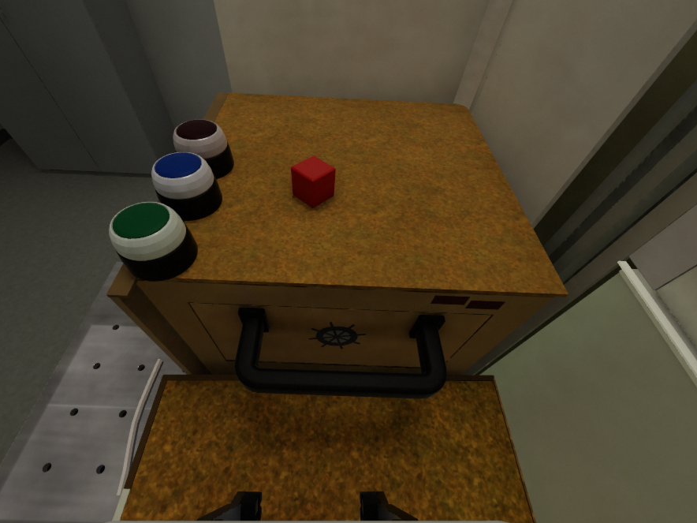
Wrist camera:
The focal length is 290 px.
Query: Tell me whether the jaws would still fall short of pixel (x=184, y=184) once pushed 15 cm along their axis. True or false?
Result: false
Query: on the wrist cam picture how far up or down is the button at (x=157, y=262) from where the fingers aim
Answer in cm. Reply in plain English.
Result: In the wrist view, the vertical jog that puts the tool tip in line with the button at (x=157, y=262) is 16.8 cm up.
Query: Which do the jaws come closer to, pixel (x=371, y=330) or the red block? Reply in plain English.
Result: From the fingertips, the nearer of pixel (x=371, y=330) and the red block is pixel (x=371, y=330).
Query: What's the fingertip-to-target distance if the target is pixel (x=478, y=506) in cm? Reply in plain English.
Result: Pixel (x=478, y=506) lies roughly 28.0 cm from the fingertips.
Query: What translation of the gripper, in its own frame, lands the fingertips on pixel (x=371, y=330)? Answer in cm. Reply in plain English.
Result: In the end effector's own frame, reaching pixel (x=371, y=330) takes a move of 6.4 cm right, 11.5 cm up and 14.8 cm forward.
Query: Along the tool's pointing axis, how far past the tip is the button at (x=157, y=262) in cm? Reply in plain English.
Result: Projected onto the approach axis, the distance from the fingertips to the button at (x=157, y=262) comes to 4.6 cm.
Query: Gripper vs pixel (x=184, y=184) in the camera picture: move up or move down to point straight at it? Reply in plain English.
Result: To be aimed dead at pixel (x=184, y=184), I should move in my camera view up.
